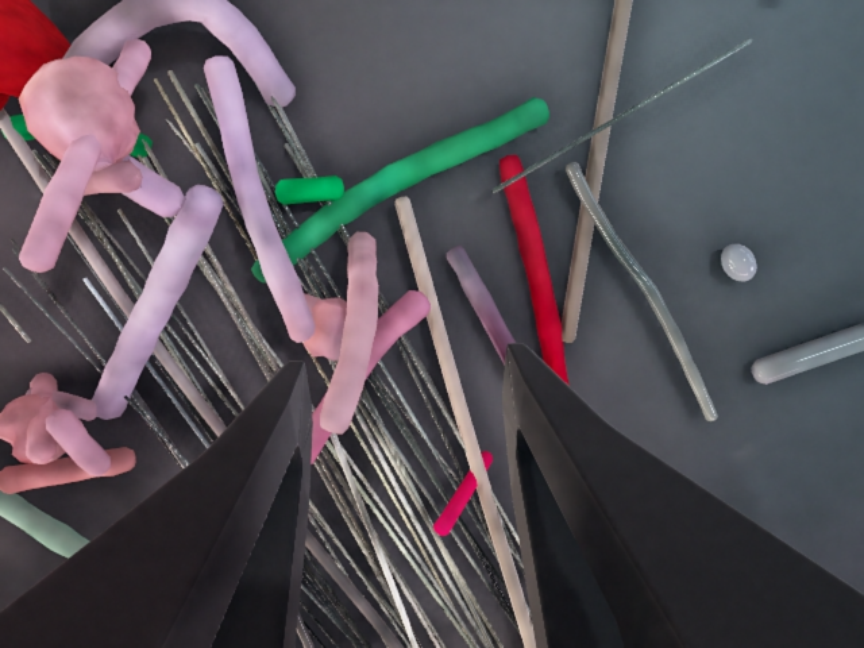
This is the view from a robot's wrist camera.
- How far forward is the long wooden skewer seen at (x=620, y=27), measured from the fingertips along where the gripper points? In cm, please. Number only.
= 9.6
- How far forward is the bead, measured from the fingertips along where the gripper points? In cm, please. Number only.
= 6.4
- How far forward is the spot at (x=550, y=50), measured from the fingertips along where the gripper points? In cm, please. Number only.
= 9.7
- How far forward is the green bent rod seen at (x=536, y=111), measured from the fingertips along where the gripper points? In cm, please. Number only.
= 8.4
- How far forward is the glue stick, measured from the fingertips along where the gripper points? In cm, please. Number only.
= 5.2
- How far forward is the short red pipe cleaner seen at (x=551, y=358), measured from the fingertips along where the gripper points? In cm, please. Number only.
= 5.3
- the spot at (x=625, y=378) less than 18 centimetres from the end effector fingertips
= yes
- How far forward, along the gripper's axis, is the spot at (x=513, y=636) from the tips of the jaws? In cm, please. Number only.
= 1.5
